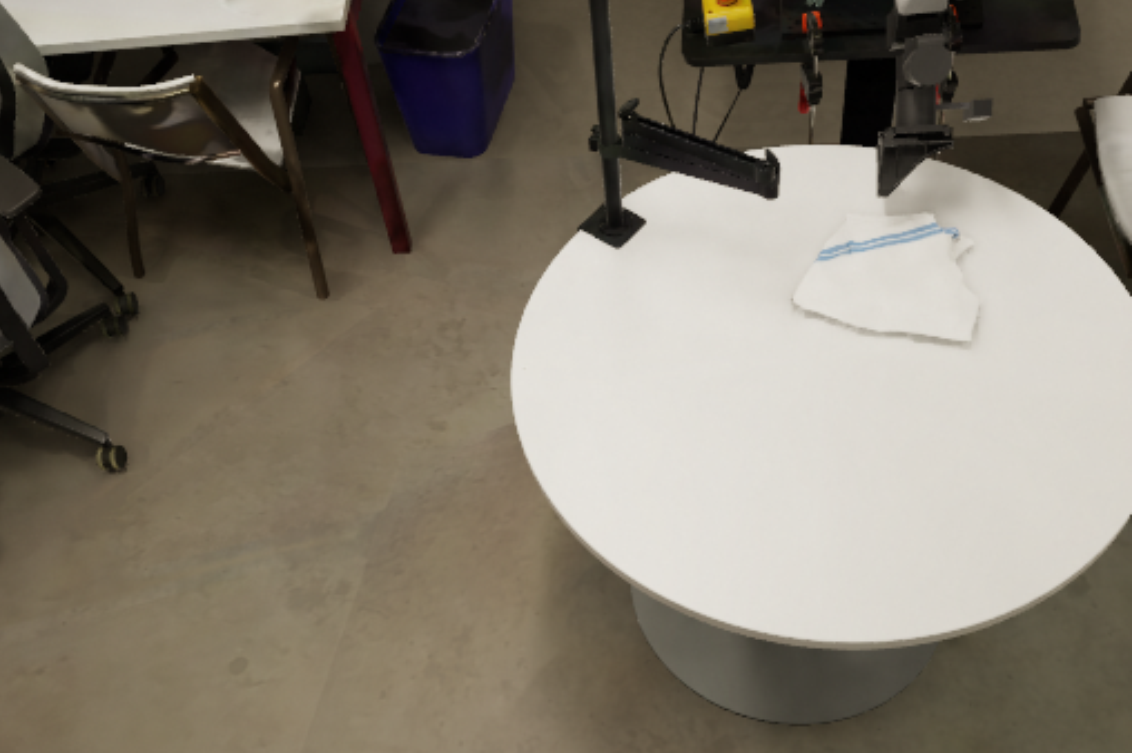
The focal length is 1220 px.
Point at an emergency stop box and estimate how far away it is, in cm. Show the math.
Location: (716, 21)
Edge pixels: (686, 21), (753, 12)
Apparent span = √((753 − 686)² + (21 − 12)²) = 68 px
True span ≈ 11.2 cm
Depth = focal length × true span / apparent span = 1220 × 11.2 / 68 = 200.9 cm
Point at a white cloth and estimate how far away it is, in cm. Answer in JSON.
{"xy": [867, 277], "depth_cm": 183.7}
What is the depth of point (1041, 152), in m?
2.851
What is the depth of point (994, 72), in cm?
302.4
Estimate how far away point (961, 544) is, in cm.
158.4
